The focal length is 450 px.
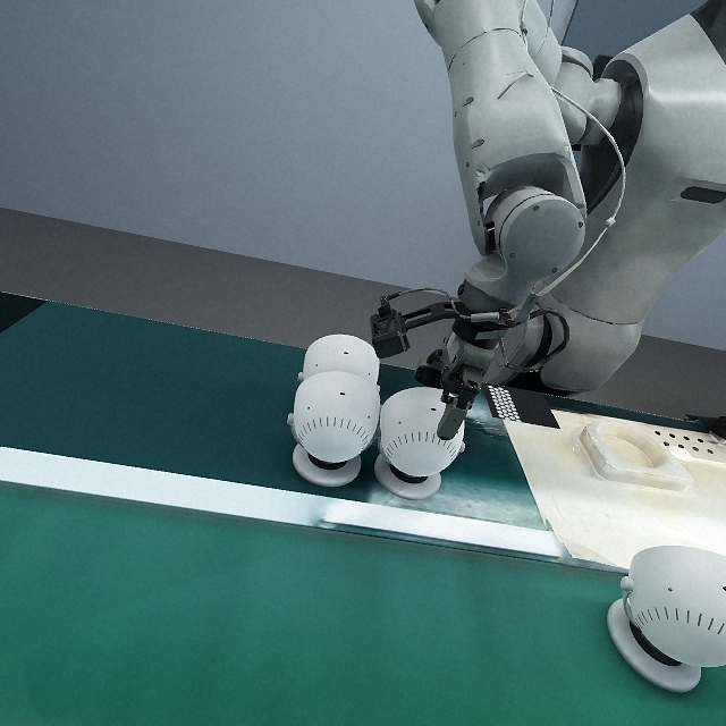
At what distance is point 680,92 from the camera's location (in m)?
0.651

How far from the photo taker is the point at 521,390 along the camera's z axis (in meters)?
0.901

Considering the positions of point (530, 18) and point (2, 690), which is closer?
point (2, 690)

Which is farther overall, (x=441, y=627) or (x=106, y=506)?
(x=106, y=506)

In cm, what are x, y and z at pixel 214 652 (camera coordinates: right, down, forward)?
(-13.5, 26.5, 41.2)

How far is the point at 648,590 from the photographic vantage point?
1.498 feet

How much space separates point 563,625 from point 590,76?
2.582 feet

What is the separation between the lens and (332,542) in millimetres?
532

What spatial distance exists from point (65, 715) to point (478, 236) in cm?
54.9

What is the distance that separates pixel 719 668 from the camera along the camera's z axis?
497mm

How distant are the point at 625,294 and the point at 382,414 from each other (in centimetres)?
57.0

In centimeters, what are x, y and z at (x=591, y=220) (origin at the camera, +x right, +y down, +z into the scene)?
(41.3, -25.7, 81.4)

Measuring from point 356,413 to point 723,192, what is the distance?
2.196ft

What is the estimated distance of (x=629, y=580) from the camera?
1.573 feet

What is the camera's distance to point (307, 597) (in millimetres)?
472

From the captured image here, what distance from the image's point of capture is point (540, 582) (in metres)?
0.543

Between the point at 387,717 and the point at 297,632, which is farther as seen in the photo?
the point at 297,632
